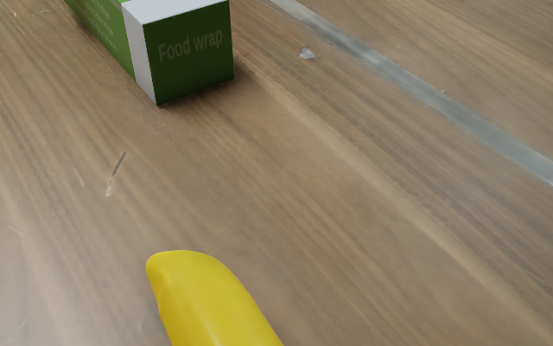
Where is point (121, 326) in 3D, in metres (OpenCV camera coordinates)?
(-0.068, 0.068, 0.271)

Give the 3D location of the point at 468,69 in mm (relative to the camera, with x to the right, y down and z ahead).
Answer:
(133, -71, 425)

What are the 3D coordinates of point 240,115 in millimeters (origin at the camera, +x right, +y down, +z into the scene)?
(-23, -36, 389)

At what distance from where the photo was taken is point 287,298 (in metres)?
0.281

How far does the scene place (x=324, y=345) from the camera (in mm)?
262

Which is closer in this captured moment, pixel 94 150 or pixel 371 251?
pixel 371 251

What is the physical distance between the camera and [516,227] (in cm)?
31.2

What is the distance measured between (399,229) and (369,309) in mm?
53

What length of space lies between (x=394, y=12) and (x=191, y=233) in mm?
276

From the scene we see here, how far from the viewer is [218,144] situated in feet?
1.204

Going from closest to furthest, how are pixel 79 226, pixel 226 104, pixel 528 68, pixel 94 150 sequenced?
pixel 79 226
pixel 94 150
pixel 226 104
pixel 528 68

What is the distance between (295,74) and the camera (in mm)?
424

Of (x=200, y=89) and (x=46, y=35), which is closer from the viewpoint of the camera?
(x=200, y=89)

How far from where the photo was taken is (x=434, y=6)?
1.634 feet

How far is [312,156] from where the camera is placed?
1.171 feet

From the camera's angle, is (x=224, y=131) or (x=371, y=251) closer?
(x=371, y=251)

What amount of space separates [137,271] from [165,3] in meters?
0.173

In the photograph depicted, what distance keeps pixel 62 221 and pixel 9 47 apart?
0.203 metres

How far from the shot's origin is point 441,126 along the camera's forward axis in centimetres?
37.7

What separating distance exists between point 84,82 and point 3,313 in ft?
0.627

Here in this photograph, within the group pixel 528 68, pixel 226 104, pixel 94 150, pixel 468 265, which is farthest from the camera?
pixel 528 68

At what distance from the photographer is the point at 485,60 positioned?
17.10 inches

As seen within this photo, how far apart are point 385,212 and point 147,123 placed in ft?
0.526
